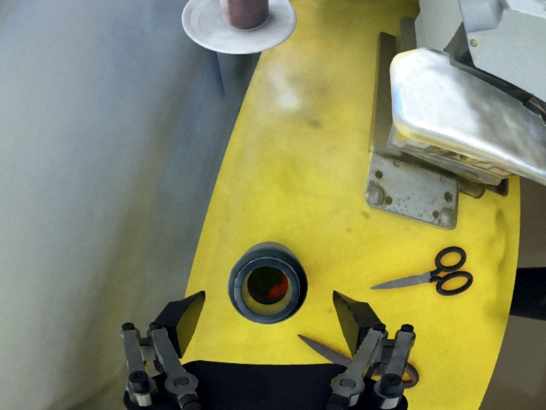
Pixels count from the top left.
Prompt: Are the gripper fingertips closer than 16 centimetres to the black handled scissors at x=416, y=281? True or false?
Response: false

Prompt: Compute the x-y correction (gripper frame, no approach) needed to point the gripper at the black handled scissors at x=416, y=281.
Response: right: 18.7 centimetres and down: 5.1 centimetres

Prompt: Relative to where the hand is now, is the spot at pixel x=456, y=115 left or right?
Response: right

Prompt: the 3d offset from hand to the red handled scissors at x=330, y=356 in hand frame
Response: right: 7.2 centimetres, down: 13.2 centimetres and forward: 8.8 centimetres

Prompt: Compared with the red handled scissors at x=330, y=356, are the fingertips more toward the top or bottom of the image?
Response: top

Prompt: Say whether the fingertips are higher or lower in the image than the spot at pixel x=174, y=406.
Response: higher

